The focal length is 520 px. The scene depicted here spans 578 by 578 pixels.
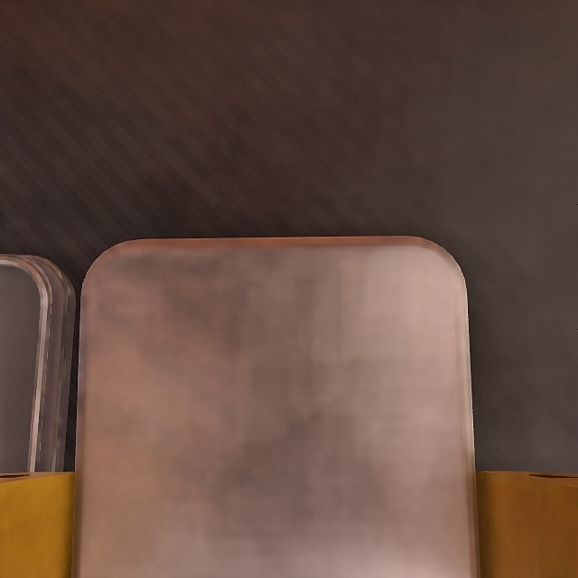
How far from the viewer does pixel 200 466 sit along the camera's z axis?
0.076m

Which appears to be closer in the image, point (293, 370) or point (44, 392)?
point (293, 370)

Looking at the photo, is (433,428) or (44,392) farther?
(44,392)

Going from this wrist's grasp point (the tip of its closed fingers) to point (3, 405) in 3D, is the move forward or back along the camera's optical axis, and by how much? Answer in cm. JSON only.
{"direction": "forward", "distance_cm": 1.9}

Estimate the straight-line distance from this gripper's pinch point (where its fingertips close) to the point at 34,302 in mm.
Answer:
61

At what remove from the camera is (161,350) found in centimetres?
7.8

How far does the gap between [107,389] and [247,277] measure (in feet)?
0.088

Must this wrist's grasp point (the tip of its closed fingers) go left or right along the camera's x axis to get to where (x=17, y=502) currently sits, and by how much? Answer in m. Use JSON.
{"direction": "left", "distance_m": 0.031}

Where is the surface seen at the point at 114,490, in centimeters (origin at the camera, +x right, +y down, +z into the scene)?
(-2.6, 3.0, 7.6)

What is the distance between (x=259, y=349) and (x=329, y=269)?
1.6cm

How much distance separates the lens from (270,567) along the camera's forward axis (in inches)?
2.92

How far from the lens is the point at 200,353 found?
0.255ft

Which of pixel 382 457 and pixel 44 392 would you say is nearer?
pixel 382 457

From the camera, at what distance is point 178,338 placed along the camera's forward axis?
0.256 feet

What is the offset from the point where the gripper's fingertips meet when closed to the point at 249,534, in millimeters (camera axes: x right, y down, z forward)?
(-4, 1, -6)

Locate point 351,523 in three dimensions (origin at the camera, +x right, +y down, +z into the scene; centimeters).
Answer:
(0.9, 3.4, 7.5)

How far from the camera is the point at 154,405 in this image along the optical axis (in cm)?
7.7

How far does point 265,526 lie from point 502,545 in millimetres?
33

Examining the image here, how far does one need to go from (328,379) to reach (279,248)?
21mm

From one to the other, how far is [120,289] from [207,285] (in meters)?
0.013

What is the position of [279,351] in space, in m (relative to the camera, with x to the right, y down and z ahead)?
(-0.001, 0.009, 0.078)

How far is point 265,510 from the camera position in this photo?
7.5cm

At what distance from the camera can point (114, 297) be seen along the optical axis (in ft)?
0.259

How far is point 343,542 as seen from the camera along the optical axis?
0.244ft

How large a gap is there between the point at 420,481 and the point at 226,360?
3.3 centimetres
